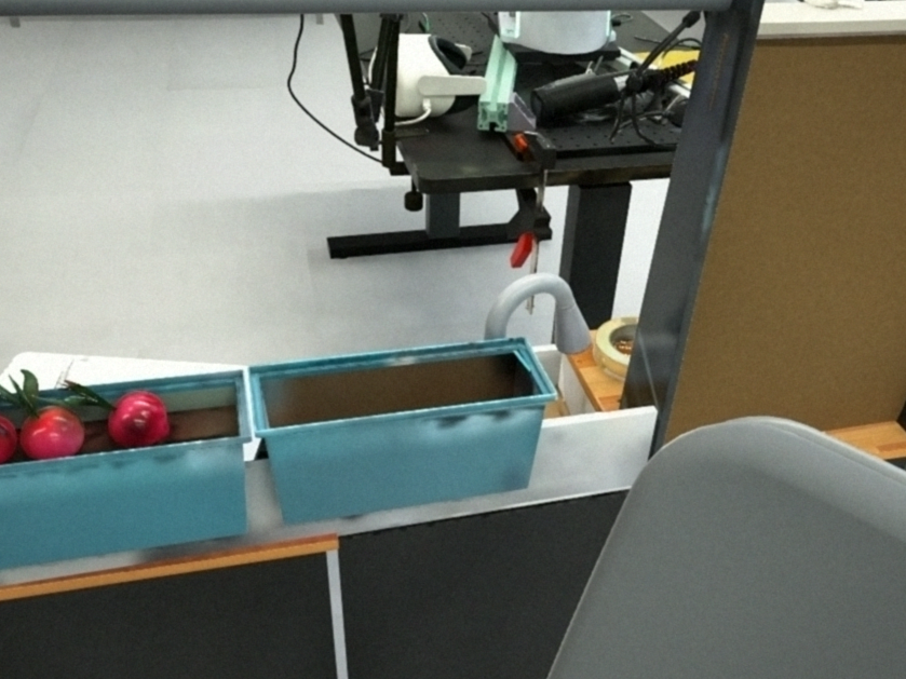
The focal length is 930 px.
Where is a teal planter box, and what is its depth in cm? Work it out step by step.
Pixel: (386, 440)
Edge pixels: (266, 445), (544, 414)
Apparent span = √((544 − 266)² + (445 − 414)²) = 280 px
Actual span ≈ 24.2 cm
Distance = focal length × actual span ÷ apparent span = 930 × 24.2 ÷ 280 = 80.4 cm
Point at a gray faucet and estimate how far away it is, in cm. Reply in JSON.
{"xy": [567, 328], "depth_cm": 93.1}
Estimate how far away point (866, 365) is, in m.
1.014
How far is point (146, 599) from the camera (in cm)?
89.1
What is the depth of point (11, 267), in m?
2.314
